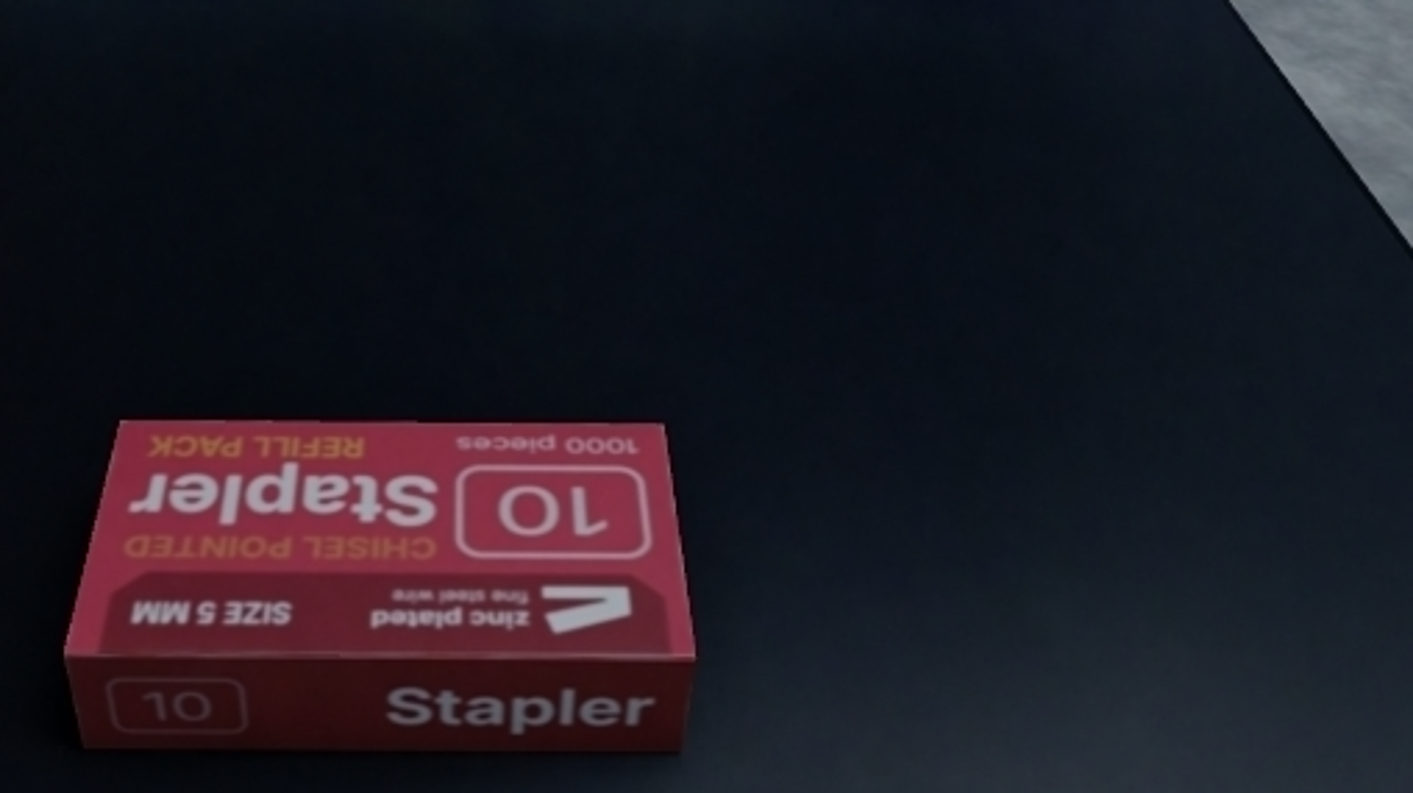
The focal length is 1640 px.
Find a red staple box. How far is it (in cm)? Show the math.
Pixel: (432, 532)
Edge pixels: (80, 585), (686, 585)
Size in the image = 686 − 80 = 606 px
Physical size ≈ 5.0 cm
Depth = focal length × physical size ÷ size in the image = 1640 × 5.0 ÷ 606 = 13.5 cm
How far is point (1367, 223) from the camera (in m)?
0.203
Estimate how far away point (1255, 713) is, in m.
0.144
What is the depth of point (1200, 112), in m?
0.223
